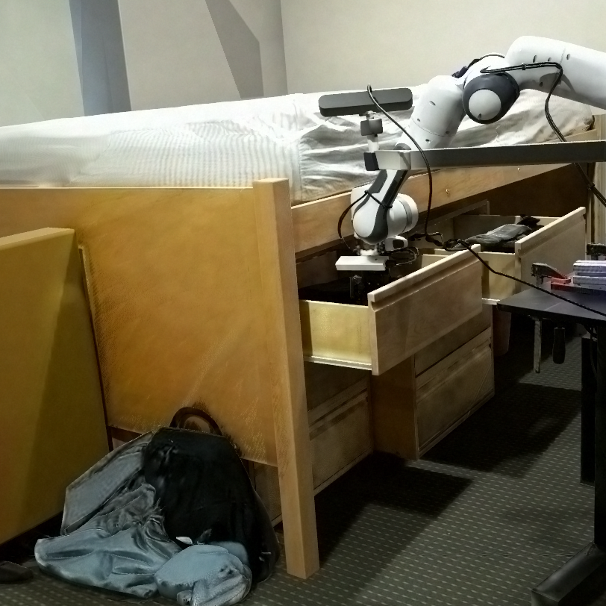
In terms of depth, which comes first from the camera: the clothes at (x=103, y=514) or point (x=600, y=353)?
Point (x=600, y=353).
Give me the range from the camera to the drawer at (x=448, y=405). No need to be exact. Don't use digits.
Three hundred four centimetres.
Need the closer of the black backpack at (x=225, y=506) and point (x=345, y=380) to the camera.
The black backpack at (x=225, y=506).
depth of point (x=95, y=580)
No need to be exact. Don't use digits.
Two hundred twenty-seven centimetres.
How do point (x=316, y=406) and point (x=571, y=389) compare, which is closer to the camera?
Point (x=316, y=406).
How far does point (x=522, y=548) lie from the point of view of this shot? No need to be exact. Don't use digits.
Two hundred thirty-one centimetres.
Depth estimate for point (x=119, y=196), please. No need to be exact. Don't use digits.
Two hundred thirty-six centimetres.
